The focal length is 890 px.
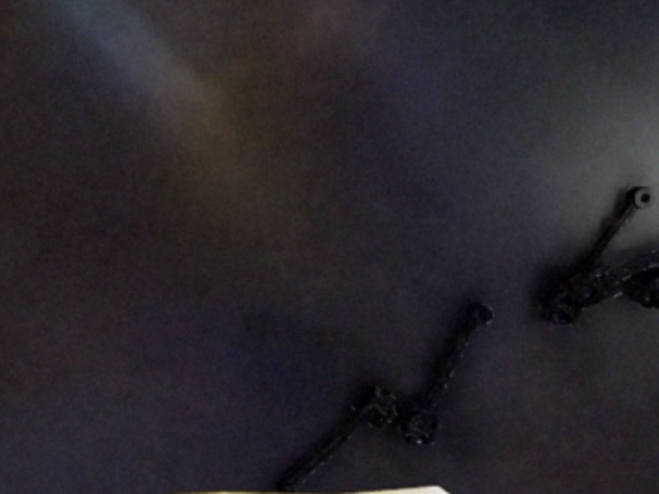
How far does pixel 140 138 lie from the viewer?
0.889 ft

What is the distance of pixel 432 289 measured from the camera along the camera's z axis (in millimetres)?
289

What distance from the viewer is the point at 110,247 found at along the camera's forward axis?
273 millimetres

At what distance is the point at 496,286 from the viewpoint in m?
0.292

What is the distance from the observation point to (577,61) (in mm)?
289

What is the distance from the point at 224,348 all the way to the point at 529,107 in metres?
0.120

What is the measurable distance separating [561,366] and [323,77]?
12.0 centimetres

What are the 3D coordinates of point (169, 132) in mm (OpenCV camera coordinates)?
(-49, -35, 272)

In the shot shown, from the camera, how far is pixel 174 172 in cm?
27.4

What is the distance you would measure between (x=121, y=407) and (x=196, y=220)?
0.065 m

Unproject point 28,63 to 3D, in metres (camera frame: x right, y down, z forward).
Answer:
(-0.091, -0.056, 0.264)

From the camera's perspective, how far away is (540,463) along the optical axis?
0.984 feet

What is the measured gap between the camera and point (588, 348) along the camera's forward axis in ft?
0.979

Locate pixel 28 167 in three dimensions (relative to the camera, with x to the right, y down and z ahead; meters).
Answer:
(-0.093, -0.025, 0.267)

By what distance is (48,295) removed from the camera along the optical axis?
0.271m

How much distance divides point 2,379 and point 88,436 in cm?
3.3
